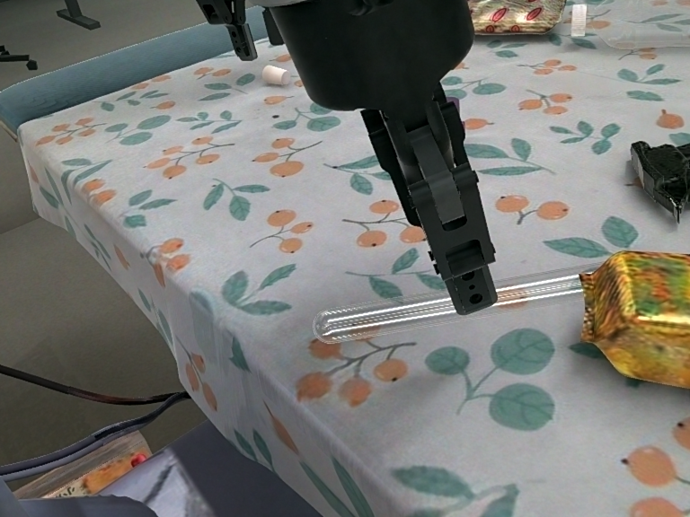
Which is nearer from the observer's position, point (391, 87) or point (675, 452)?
point (391, 87)

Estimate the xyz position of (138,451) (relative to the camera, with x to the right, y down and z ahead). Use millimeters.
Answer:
(-316, 297, 994)

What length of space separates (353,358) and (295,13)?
0.19 metres

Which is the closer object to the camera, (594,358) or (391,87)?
(391,87)

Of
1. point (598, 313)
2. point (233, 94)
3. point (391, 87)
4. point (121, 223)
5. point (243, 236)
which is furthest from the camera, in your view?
point (233, 94)

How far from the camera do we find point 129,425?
61.7 centimetres

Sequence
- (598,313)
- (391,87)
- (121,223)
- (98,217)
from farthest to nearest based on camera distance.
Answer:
(98,217)
(121,223)
(598,313)
(391,87)

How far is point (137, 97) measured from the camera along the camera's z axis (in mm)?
756

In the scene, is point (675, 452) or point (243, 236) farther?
point (243, 236)

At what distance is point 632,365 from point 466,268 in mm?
104

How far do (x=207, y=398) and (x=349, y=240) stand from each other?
152 mm

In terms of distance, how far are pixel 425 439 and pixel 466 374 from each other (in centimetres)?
4.7

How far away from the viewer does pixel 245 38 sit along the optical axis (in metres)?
0.67

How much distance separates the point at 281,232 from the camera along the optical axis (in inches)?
18.64

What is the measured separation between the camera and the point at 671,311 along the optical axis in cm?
28.9

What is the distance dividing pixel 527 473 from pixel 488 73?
481mm

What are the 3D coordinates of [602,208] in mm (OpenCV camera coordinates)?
(176, -34, 444)

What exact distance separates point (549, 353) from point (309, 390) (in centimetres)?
12.9

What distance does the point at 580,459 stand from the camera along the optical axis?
29.0 centimetres

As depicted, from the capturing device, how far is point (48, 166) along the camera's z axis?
649 mm

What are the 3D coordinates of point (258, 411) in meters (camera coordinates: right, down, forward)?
(-0.054, 0.095, 0.403)

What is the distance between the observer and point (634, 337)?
0.30 metres

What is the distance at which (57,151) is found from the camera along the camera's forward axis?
0.66 m
